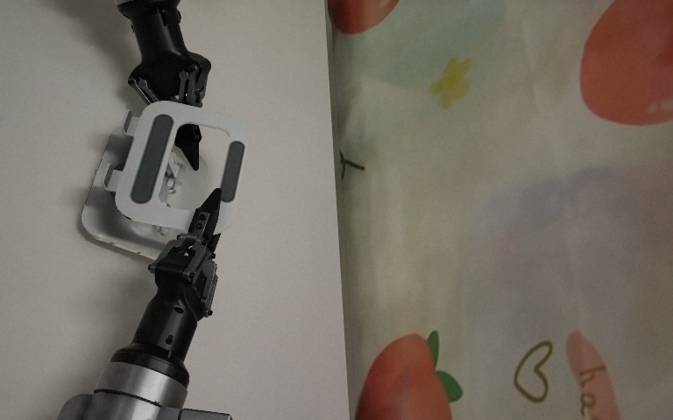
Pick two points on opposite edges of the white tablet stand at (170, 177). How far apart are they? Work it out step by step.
Actual size ≈ 16.8 cm
Endpoints: (143, 255), (196, 106)
Size in pixels = √((196 - 143)² + (255 - 106)²) = 158 px
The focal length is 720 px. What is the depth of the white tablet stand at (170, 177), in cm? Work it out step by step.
Depth = focal length · actual size / size in pixels = 720 · 16.8 / 158 = 76.6 cm
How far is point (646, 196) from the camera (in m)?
0.668
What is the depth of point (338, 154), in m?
1.063
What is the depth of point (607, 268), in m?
0.670
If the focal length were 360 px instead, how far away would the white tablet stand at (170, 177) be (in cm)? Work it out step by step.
Depth = focal length · actual size / size in pixels = 360 · 16.8 / 158 = 38.3 cm
